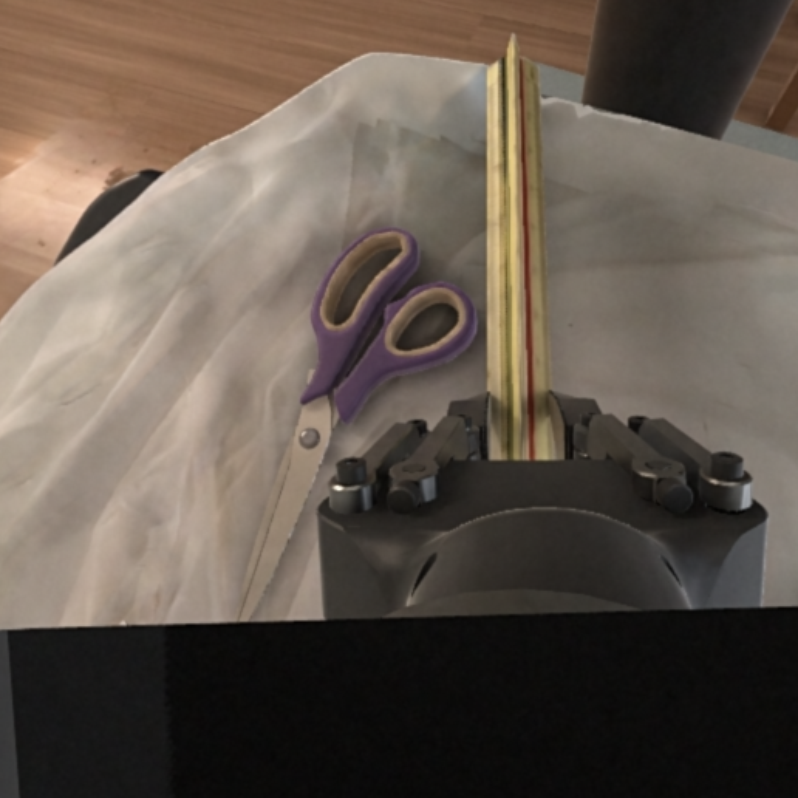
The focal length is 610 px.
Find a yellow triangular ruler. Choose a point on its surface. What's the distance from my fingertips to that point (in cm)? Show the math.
Where the fingertips would meet: pixel (519, 399), depth ≈ 24.3 cm
Yellow triangular ruler: pixel (526, 344), depth ≈ 24.3 cm
Forward = object depth - fingertip depth = 24.3 - 24.3 = 0.0 cm
Right of the fingertips ≈ 0.3 cm
Down from the fingertips ≈ -2.2 cm
Total distance = sqrt(forward^2 + right^2 + down^2) = sqrt(0.0^2 + 0.3^2 + (-2.2)^2) = 2.2 cm
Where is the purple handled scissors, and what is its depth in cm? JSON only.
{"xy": [305, 441], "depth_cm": 27.2}
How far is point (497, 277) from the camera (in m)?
0.258
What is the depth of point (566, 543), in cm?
8.9
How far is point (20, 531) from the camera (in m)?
0.271
